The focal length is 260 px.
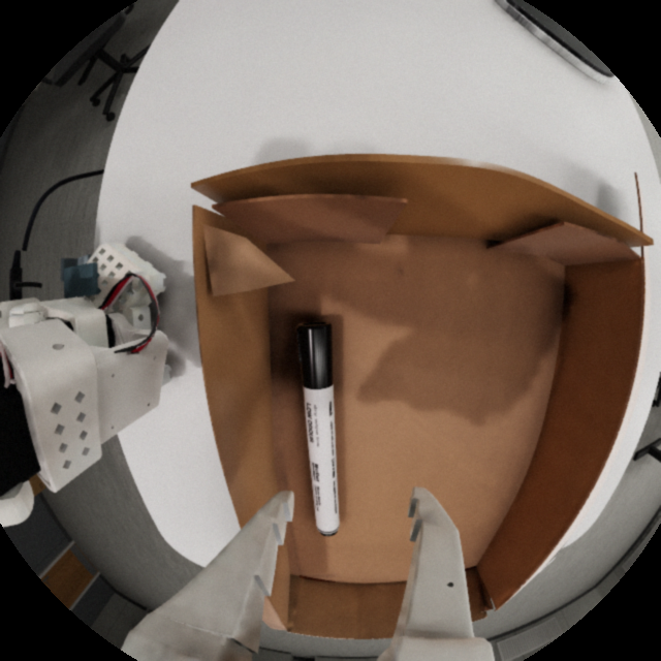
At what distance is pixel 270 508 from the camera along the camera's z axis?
6.9 centimetres

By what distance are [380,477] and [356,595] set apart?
0.159 m

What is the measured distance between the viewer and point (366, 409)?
0.138m

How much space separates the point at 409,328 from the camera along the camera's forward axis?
130 millimetres

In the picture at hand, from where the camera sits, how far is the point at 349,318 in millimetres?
131

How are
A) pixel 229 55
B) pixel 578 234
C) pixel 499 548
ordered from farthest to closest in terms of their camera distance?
1. pixel 499 548
2. pixel 229 55
3. pixel 578 234

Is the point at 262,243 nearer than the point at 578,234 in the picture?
No

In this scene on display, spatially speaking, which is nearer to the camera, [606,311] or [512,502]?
[606,311]

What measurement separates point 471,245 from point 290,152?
110 millimetres

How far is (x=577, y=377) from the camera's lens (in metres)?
0.106

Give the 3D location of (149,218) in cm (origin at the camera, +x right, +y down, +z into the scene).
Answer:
(-11.7, -7.2, 13.1)

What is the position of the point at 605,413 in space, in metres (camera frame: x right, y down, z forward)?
(0.148, 0.045, 0.081)

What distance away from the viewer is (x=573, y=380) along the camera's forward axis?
0.358 ft

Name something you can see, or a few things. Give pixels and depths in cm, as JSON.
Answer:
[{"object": "white pen", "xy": [326, 497], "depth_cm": 13.3}]

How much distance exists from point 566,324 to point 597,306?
0.092 feet

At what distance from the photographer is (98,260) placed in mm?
116

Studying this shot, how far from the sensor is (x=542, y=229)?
2.88 inches

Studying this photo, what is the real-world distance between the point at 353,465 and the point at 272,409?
60 mm
